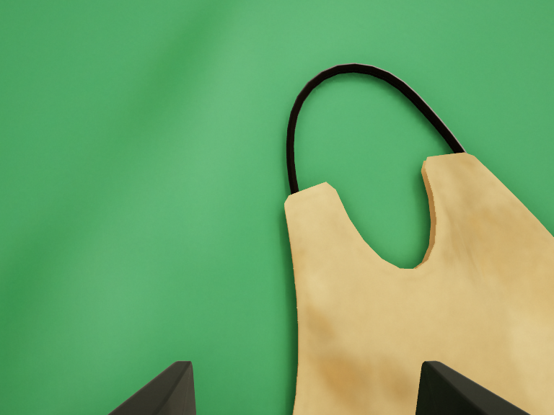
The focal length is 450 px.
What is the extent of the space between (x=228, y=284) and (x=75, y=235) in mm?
50

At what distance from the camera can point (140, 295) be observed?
0.437ft

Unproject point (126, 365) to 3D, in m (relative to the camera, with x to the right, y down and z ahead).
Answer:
(-0.043, 0.045, 0.128)

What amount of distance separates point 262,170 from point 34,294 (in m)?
0.078

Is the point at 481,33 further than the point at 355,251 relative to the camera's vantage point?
Yes

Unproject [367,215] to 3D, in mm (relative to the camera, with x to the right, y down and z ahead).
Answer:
(28, 3, 139)

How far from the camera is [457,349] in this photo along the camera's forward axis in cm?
12.2

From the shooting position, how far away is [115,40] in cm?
15.4

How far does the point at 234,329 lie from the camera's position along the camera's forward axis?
0.429 feet

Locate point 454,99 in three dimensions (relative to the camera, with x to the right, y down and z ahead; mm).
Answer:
(59, -36, 149)

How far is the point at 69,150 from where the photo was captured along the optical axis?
0.474ft

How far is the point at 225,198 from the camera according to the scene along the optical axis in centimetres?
14.0

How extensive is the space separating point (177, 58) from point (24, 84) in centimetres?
5.2

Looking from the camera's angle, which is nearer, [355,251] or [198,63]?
[355,251]

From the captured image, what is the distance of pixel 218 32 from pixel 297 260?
8.4 cm

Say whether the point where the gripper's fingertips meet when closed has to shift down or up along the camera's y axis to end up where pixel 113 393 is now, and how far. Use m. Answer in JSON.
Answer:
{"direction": "down", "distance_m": 0.020}

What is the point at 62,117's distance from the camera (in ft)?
0.483

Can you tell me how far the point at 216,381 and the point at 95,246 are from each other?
0.054m

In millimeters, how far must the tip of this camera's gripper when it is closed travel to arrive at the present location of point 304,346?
43

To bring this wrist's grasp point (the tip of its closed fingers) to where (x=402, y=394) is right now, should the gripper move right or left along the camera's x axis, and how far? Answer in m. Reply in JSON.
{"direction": "right", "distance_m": 0.028}

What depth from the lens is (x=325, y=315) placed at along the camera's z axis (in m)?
0.125

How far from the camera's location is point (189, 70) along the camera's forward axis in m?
0.151

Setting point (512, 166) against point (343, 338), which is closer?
point (343, 338)

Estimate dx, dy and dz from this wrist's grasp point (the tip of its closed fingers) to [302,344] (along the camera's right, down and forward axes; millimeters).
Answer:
(2, 5, 43)

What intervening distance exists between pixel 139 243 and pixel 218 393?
50 millimetres
